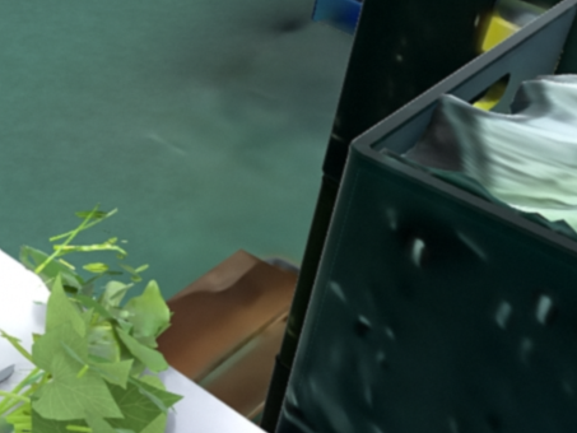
Relative to the camera, the spot at (354, 428) sits at a depth of 707 mm.
The spot at (427, 385) and the spot at (354, 428) are 79 mm apart.
Given the spot at (515, 46) and the spot at (427, 385), the farther one from the lens is the spot at (515, 46).
The spot at (426, 432) is at a depth of 672 mm.
The distance from the camera to the spot at (469, 190) is 602 mm.
The nearer to the camera, of the spot at (483, 220) and the spot at (403, 101), is the spot at (483, 220).
As the crow flies, the spot at (426, 432) to the spot at (515, 46) is 318 mm.
